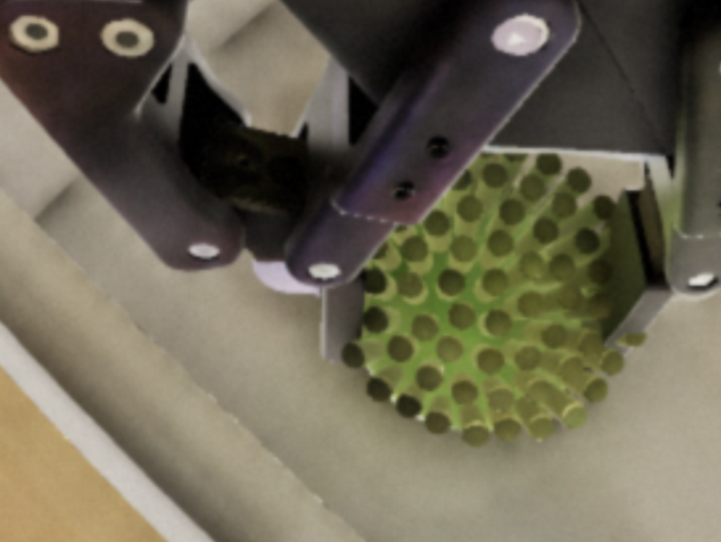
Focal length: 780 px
### Which is at less depth: the spot at pixel (577,310) or the spot at pixel (606,144)?
spot at pixel (606,144)

### Depth reading at the spot at pixel (91,503) (inches)?
3.3

### For my depth test, please say which of the spot at pixel (315,175) and the spot at pixel (286,429) is the farther object.
spot at pixel (286,429)

